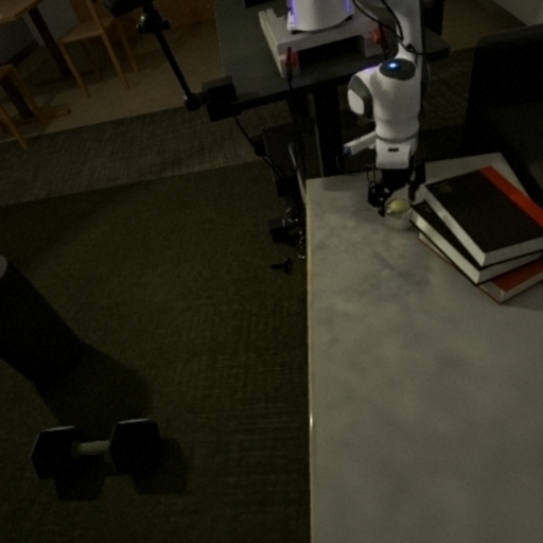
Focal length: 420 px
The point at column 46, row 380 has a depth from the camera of 4.8 feet.
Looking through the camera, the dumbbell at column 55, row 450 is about 3.8 feet away.
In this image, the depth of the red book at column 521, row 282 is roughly 2.7 feet.
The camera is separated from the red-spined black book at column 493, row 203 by 2.8 feet.
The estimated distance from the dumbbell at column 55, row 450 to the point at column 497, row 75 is 5.7 feet.
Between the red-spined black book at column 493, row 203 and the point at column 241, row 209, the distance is 4.2 feet.
